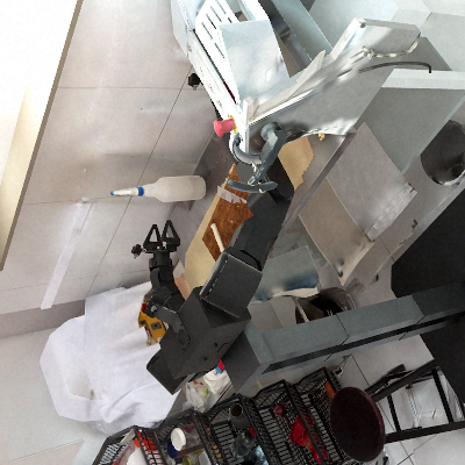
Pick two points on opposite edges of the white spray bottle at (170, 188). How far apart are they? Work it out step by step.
Physical size ≈ 21.9 cm
Opposite edges: (144, 190), (205, 187)
Size in pixels = √((205 - 144)² + (190 - 187)²) = 61 px
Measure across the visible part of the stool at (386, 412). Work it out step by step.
Physical size ≈ 46.1 cm
Opposite edges: (332, 431), (444, 392)
Size in pixels = √((444 - 332)² + (431 - 392)²) = 119 px
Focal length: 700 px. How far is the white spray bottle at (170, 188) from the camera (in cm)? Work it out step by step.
Distance from the camera = focal length · physical size / size in pixels = 700 · 21.9 / 61 = 251.3 cm
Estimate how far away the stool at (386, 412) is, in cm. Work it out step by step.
Distance from the camera = focal length · physical size / size in pixels = 700 · 46.1 / 119 = 271.2 cm
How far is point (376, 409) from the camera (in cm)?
248.3
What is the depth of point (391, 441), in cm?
254.7
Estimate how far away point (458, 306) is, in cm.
217.2
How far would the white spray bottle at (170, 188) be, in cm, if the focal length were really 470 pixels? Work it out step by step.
Distance from the camera = focal length · physical size / size in pixels = 470 · 21.9 / 61 = 168.7 cm
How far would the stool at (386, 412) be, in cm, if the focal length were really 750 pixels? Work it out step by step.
Distance from the camera = focal length · physical size / size in pixels = 750 · 46.1 / 119 = 290.5 cm
